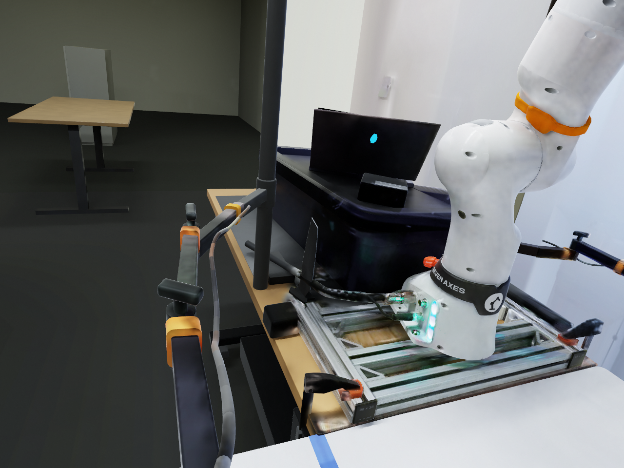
Q1. If I drew a straight line from the small black box seen at [390, 197] to the laptop seen at [408, 143], how long would it be? (Unit: inches)
A1. 7.3 inches.

Q2. Please identify which of the small black box seen at [390, 197] and the spot at [458, 301] is nearest the camera.
A2. The spot at [458, 301].

Q3. Which is the more distant of the spot at [529, 384] and the spot at [287, 164]?
A3. The spot at [287, 164].

Q4. Give the depth of the laptop seen at [408, 143] relative to the camera. (Unit: inches)
A4. 39.8 inches.

Q5. How far off is the spot at [286, 172] from whoever took this picture? (Unit: inches)
A5. 42.7 inches.

